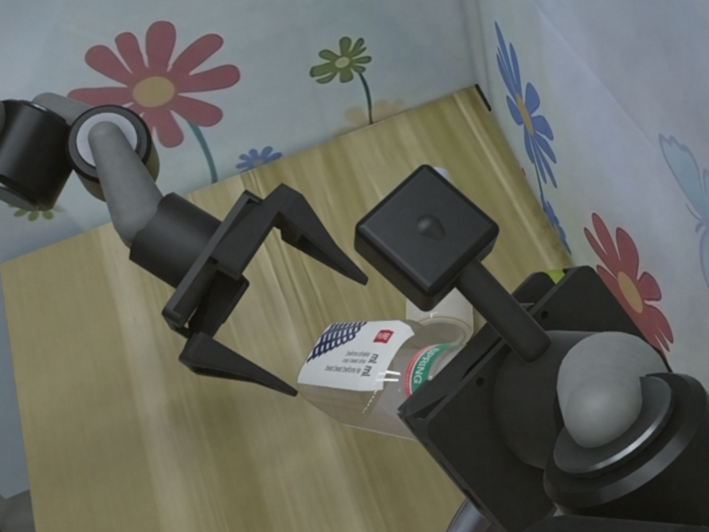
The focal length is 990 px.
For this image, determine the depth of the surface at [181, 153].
Roughly 114.6 cm.

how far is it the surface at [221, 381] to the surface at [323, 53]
They're about 37.2 cm apart.

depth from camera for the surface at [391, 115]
The camera is 119.8 cm from the surface at [391, 115].

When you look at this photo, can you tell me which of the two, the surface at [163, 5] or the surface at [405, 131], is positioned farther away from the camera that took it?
Farther: the surface at [405, 131]

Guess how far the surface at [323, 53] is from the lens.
109.2 cm, roughly.

